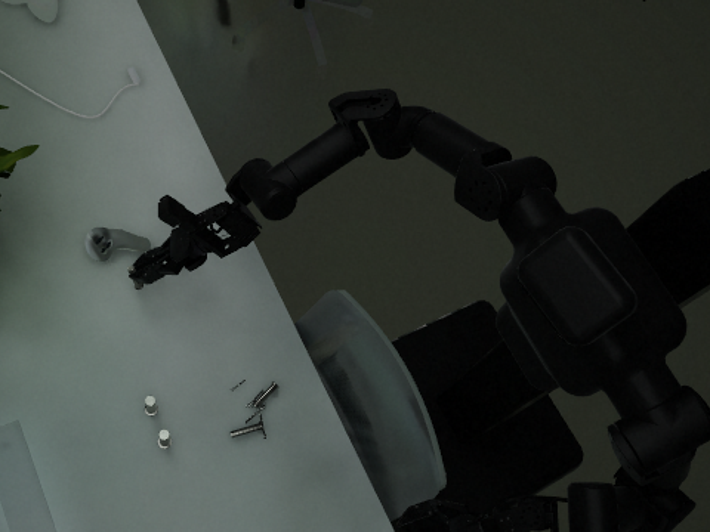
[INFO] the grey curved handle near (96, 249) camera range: 157 cm
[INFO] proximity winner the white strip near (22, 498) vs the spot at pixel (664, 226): the spot at pixel (664, 226)
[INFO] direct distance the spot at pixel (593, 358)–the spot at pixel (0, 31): 155 cm
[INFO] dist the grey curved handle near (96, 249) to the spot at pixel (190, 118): 41 cm
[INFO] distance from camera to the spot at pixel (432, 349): 220 cm
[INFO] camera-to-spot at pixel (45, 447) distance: 141 cm
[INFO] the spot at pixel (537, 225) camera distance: 117 cm
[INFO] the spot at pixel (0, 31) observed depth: 179 cm
